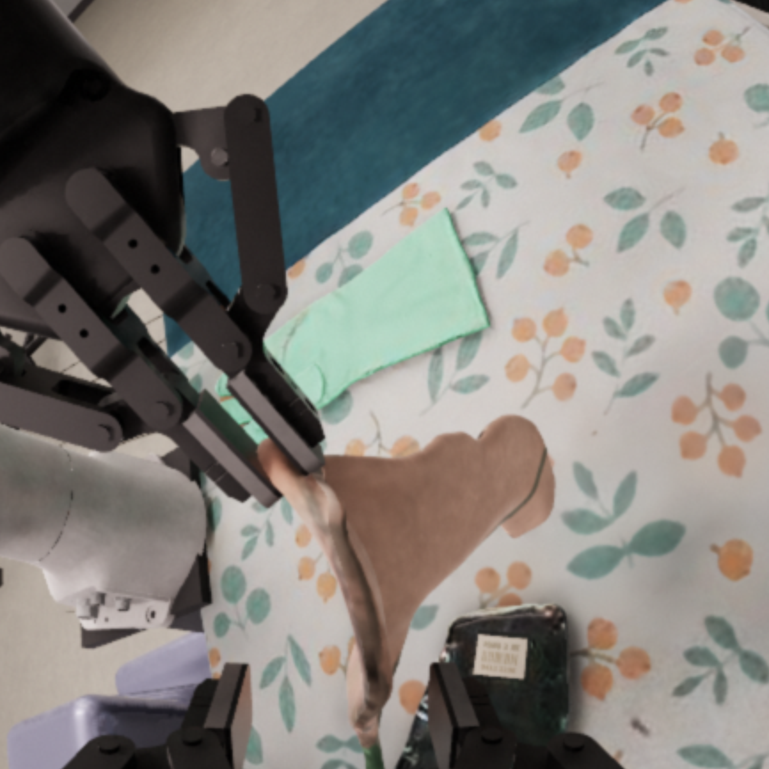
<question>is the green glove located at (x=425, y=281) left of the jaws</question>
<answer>no</answer>
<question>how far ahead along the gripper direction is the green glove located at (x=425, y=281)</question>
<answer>16.0 in</answer>
